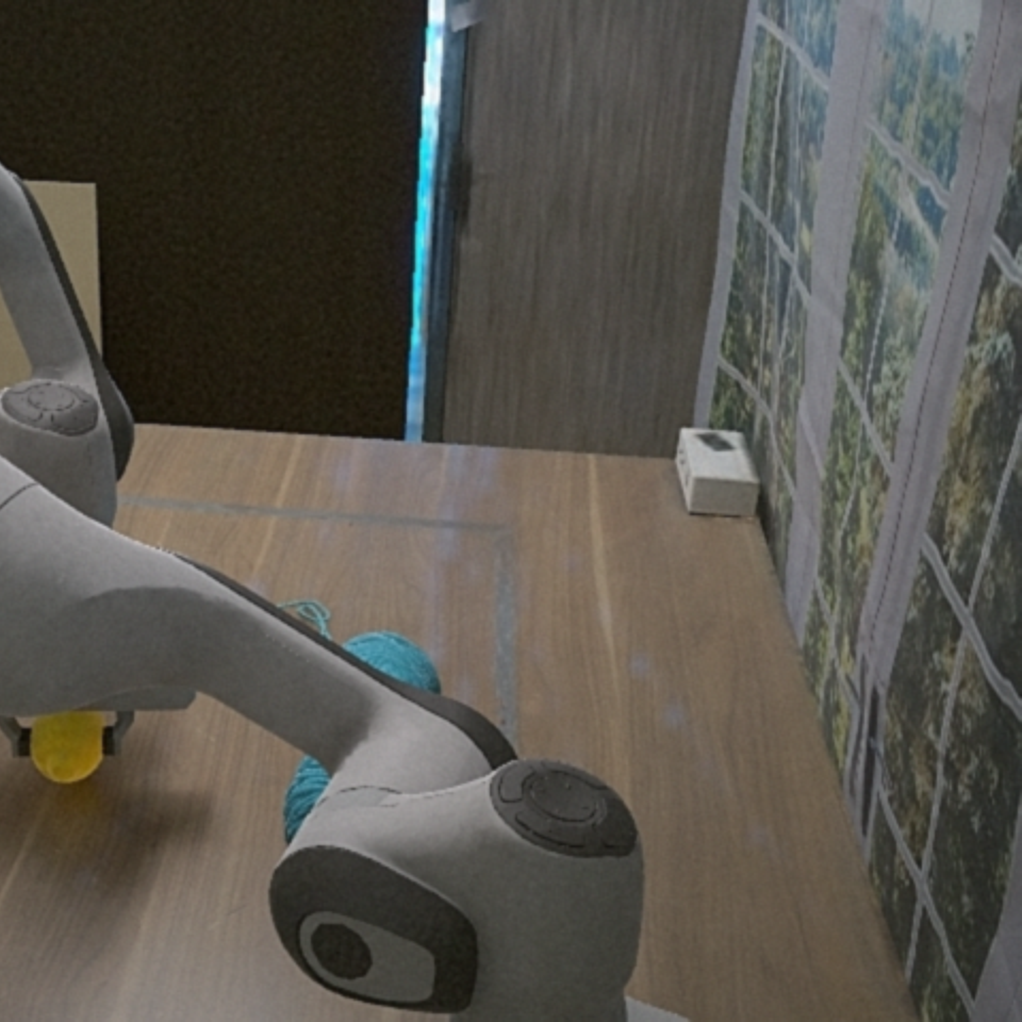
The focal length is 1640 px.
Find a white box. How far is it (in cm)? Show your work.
Position in the image: (716, 467)
Opposite edges: (679, 472), (757, 472)
Size in pixels = 757 - 679 = 78 px
Actual size ~ 9.1 cm
Depth = focal length * actual size / size in pixels = 1640 * 9.1 / 78 = 191.3 cm
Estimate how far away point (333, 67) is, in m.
2.957
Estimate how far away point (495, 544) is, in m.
1.709
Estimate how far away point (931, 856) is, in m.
1.069
